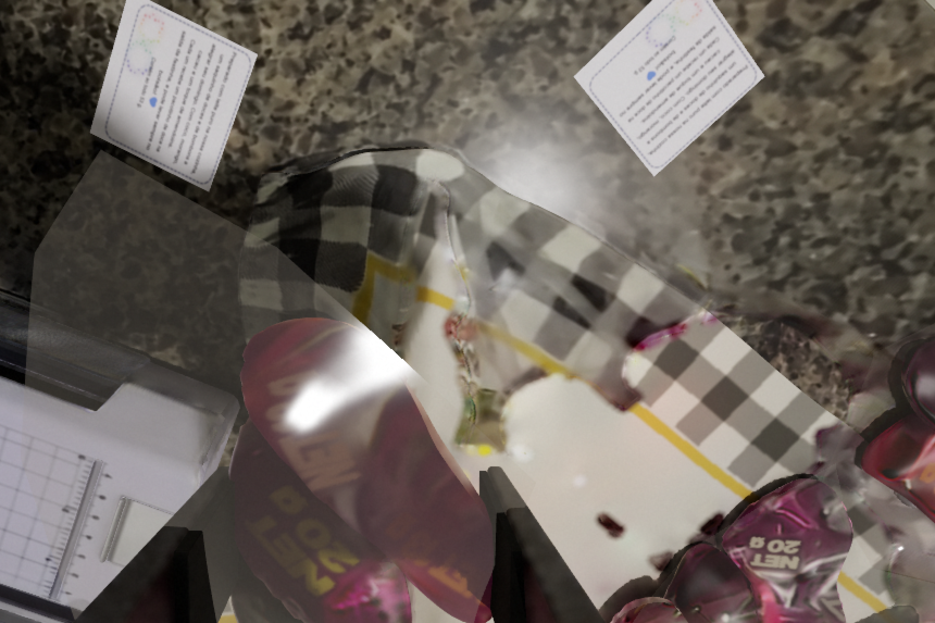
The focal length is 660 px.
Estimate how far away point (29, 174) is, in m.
0.30
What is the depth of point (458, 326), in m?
0.31
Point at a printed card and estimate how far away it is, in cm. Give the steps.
Location: (692, 53)
Opposite edges: (626, 25), (713, 122)
Size in the image = sqrt((713 - 626)^2 + (122 - 25)^2) = 130 px
True size: about 5.8 cm
Depth = focal length * true size / size in the image = 660 * 5.8 / 130 = 29.4 cm
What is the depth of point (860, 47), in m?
0.28
